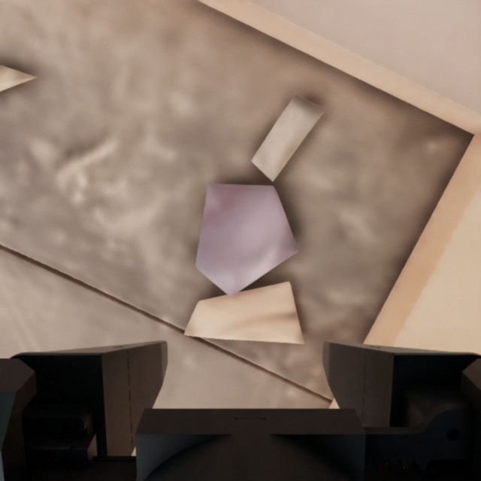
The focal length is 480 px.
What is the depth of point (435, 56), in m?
0.178
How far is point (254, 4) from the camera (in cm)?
17.5
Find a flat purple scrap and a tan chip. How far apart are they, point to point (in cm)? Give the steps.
Flat purple scrap: at (237, 225), depth: about 21.7 cm
Tan chip: at (245, 323), depth: about 23.0 cm
Offset across the image: about 4.7 cm
Depth offset = 23.0 - 21.7 = 1.3 cm
Total distance = sqrt(offset across the image^2 + depth offset^2) = sqrt(4.7^2 + 1.3^2) = 4.9 cm
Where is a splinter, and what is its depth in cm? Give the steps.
Position in the image: (285, 142)
Opposite edges: (260, 170), (311, 101)
Span in pixels = sqrt((311 - 260)^2 + (170 - 101)^2) = 86 px
Real span: about 3.7 cm
Distance = focal length * real span / span in pixels = 480 * 3.7 / 86 = 20.7 cm
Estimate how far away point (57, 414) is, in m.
0.132
